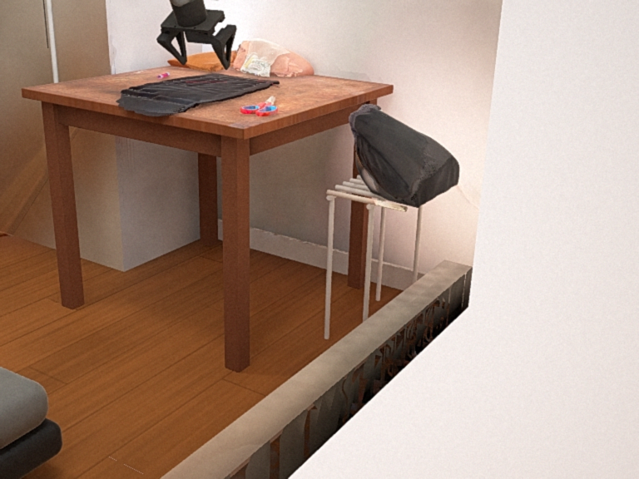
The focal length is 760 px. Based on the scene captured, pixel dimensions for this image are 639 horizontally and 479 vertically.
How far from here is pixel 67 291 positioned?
1.980 meters

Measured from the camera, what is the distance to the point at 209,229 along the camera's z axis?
2.415m

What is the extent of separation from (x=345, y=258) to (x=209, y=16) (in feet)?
3.374

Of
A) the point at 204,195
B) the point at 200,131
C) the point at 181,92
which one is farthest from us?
the point at 204,195

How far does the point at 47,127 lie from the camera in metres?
1.835

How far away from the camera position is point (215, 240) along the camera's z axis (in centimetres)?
245.4

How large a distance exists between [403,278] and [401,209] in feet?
1.756

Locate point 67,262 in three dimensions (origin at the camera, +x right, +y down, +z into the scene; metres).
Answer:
(-0.643, 0.058, 1.945)

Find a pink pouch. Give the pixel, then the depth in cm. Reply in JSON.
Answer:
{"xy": [282, 66], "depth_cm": 206.0}

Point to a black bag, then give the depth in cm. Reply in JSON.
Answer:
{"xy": [410, 180], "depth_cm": 164.2}

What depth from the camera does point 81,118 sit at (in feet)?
5.828

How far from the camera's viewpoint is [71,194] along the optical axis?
1.907m

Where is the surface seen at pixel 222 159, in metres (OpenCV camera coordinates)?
(-0.199, -0.165, 1.566)

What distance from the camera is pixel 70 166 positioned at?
74.17 inches

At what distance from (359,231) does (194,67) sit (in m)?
0.648

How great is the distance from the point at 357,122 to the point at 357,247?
0.492 metres

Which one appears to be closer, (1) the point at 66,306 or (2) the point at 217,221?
(1) the point at 66,306

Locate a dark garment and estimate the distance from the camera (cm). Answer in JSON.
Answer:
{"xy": [146, 96], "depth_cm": 172.7}

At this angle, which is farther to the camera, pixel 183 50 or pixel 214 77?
pixel 214 77

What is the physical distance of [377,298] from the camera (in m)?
2.102
